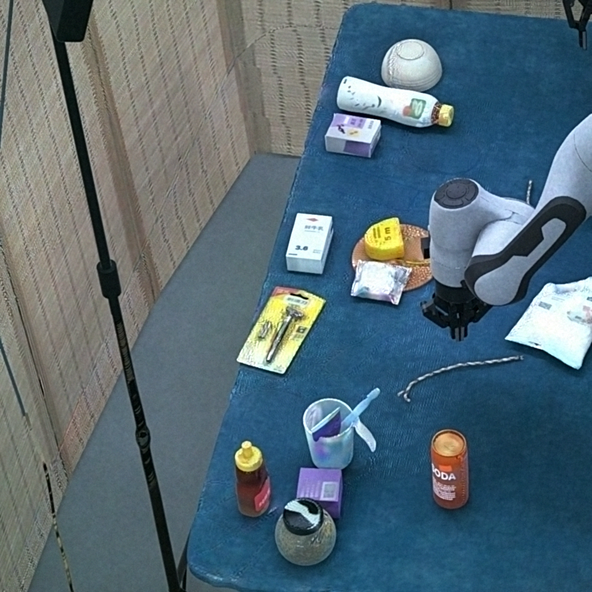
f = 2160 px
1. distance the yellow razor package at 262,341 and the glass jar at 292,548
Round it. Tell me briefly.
0.5 m
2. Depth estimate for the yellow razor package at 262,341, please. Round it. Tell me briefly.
3.8 m.
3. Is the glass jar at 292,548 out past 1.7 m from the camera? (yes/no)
yes
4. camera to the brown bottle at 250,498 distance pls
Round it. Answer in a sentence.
The camera is 3.5 m from the brown bottle at 250,498.
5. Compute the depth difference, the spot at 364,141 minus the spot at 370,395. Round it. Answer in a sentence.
The spot at 364,141 sits 0.6 m further back.
